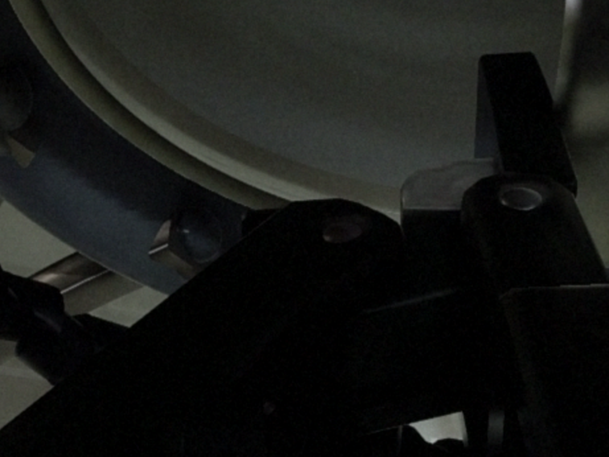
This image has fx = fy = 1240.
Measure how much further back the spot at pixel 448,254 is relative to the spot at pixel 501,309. ~2.2 centimetres
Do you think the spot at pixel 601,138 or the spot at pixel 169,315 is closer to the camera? the spot at pixel 169,315
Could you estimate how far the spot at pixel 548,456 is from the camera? ~8.6 centimetres
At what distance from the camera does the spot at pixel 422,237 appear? ~12.8 centimetres
